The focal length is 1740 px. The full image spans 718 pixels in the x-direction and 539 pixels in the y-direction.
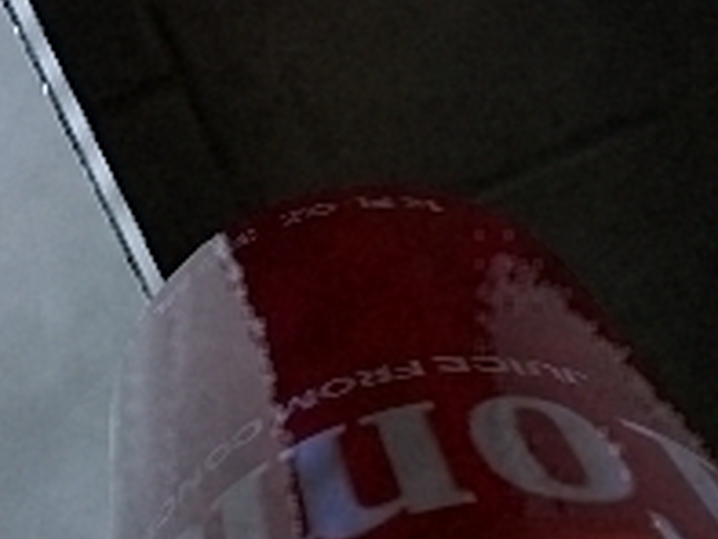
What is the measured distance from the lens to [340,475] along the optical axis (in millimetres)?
144

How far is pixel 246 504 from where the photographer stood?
0.15 meters

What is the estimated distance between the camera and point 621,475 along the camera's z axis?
0.14 meters

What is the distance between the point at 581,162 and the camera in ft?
3.73

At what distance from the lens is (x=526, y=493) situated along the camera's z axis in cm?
13.5

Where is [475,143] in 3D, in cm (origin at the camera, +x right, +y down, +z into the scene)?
(7.1, -7.8, 112.3)

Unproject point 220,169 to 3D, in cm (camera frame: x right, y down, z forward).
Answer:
(-8.7, -6.3, 110.4)

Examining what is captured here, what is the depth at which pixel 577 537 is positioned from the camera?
0.422ft

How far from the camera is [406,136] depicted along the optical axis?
1.11 metres

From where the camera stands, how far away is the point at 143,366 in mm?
203

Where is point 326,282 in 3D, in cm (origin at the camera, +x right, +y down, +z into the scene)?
(-0.4, 0.1, 18.7)

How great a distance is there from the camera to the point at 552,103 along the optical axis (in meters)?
1.12
